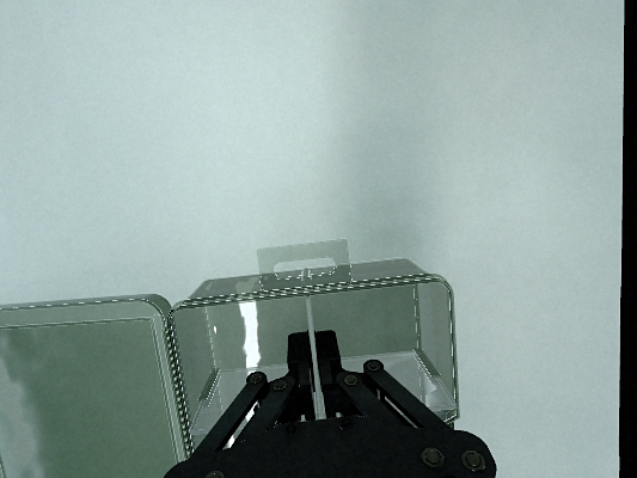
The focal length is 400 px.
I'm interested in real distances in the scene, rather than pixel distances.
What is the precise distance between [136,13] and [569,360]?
0.27 metres

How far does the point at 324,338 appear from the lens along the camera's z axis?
161mm

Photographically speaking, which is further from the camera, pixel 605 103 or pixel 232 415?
pixel 605 103

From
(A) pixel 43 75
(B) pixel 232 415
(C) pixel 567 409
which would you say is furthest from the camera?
(C) pixel 567 409

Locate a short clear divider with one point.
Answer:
(311, 328)

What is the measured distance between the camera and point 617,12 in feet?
0.62

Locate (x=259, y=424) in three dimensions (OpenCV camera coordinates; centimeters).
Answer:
(-1.9, 5.9, 12.6)

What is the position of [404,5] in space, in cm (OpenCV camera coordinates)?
(3.9, -10.6, 18.4)

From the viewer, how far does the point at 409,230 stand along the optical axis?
0.661ft

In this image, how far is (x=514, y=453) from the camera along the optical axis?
225 millimetres

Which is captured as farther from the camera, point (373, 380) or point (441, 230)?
point (441, 230)

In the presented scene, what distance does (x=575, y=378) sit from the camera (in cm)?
21.9

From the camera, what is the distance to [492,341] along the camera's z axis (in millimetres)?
213

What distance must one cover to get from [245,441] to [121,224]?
12.7 cm

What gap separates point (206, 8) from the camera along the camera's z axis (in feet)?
0.59

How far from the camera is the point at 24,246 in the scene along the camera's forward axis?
194 mm

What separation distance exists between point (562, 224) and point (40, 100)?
0.849 feet

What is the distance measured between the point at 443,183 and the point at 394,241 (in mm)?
37
